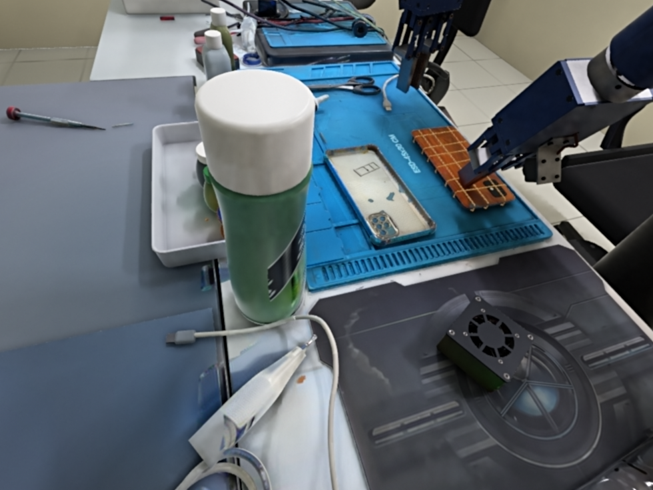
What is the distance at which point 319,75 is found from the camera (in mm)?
630

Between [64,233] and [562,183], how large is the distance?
4.125 feet

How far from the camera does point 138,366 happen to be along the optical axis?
0.288m

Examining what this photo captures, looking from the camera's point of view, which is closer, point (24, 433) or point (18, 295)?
point (24, 433)

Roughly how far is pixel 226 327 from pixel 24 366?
15.6 centimetres

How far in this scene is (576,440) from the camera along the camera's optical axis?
0.926 ft

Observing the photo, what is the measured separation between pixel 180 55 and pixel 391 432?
701mm

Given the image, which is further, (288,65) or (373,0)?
(373,0)

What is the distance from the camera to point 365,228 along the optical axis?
1.295 feet

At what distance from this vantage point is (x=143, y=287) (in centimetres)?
33.5

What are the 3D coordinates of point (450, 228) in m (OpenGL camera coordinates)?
(0.147, 0.020, -0.415)

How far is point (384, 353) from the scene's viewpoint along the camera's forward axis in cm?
31.3

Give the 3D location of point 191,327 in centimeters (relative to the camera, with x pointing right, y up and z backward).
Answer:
(-12.0, -7.2, -31.2)

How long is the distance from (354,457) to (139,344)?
0.197 meters

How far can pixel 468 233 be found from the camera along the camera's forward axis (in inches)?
16.04

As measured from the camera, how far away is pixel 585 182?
104.1cm

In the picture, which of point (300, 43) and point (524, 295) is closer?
point (524, 295)
